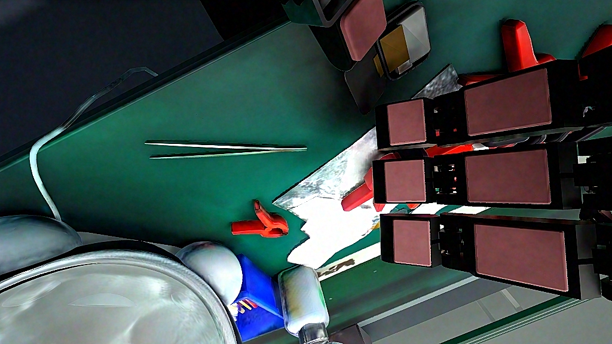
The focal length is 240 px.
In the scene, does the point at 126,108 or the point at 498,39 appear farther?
the point at 498,39

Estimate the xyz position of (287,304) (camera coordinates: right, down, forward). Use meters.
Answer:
(-0.024, 0.167, 0.298)

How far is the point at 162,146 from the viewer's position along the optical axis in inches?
6.57

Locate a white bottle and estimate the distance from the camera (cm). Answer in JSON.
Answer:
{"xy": [309, 308], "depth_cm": 28.7}

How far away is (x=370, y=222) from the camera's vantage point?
11.79 inches

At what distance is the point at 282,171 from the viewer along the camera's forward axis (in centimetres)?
21.1

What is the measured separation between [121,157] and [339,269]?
12.89 inches

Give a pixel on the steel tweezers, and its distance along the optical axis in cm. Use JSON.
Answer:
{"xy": [254, 150], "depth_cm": 18.6}

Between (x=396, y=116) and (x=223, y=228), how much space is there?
0.195 metres

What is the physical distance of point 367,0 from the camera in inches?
3.50

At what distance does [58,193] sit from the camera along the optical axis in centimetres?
17.1

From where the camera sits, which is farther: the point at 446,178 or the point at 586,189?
the point at 586,189

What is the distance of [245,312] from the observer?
0.363m

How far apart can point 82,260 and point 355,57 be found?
0.212 metres

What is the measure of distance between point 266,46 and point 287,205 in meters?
0.146

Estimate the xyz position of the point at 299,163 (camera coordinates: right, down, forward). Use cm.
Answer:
(-0.6, -0.8, 21.0)

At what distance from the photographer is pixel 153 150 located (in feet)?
0.549

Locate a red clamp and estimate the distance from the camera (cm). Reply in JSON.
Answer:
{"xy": [355, 198], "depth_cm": 23.9}

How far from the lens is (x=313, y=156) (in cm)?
20.9

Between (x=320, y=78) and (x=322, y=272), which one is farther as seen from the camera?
(x=322, y=272)
